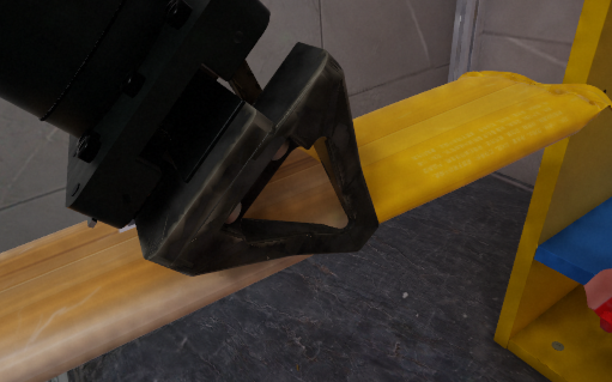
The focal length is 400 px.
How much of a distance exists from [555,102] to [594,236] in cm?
24.5

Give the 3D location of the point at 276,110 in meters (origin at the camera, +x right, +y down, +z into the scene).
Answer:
(-0.008, -0.020, 0.101)

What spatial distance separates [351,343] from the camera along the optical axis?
1.510ft

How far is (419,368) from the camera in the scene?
1.401 feet

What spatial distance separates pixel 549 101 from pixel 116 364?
0.491 metres

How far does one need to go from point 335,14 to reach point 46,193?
434mm

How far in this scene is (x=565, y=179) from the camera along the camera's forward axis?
339 mm

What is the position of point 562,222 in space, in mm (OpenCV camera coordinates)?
(232, 29, 375)

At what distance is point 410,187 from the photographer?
0.158 meters

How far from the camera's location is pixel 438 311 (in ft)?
1.608

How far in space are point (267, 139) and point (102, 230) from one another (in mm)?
96

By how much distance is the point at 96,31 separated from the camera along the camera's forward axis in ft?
0.316

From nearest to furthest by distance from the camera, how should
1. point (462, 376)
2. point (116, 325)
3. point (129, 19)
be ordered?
point (129, 19)
point (116, 325)
point (462, 376)

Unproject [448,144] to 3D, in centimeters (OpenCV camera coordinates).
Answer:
(5.9, -1.9, 17.2)

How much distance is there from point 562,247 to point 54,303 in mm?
387

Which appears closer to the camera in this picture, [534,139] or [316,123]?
[316,123]

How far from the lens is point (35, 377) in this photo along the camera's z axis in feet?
0.375

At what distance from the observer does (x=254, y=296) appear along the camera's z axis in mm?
534

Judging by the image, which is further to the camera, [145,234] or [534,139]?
[534,139]

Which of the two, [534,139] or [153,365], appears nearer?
[534,139]

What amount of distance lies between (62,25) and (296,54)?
5.6cm

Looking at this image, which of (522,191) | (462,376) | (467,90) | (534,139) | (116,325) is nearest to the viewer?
(116,325)

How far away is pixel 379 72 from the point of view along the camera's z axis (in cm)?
65.5
